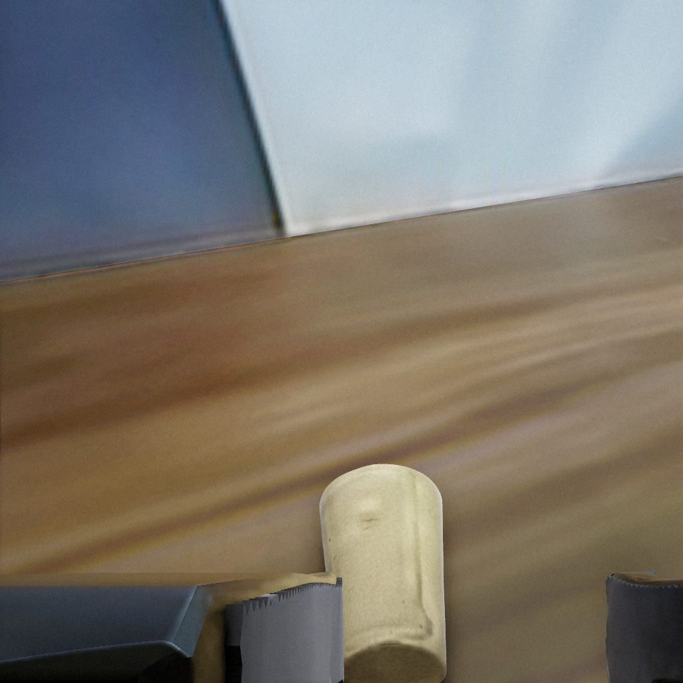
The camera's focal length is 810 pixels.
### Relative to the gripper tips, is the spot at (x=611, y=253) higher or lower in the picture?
The spot at (x=611, y=253) is higher in the picture.

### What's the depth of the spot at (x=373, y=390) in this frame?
About 18.6 cm.

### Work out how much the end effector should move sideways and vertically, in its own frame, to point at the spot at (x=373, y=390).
Shift 0.7 cm left and 1.3 cm up.

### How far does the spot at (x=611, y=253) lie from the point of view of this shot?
About 25.6 cm from the camera.

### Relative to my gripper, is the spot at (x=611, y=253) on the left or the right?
Right, judging by the image.

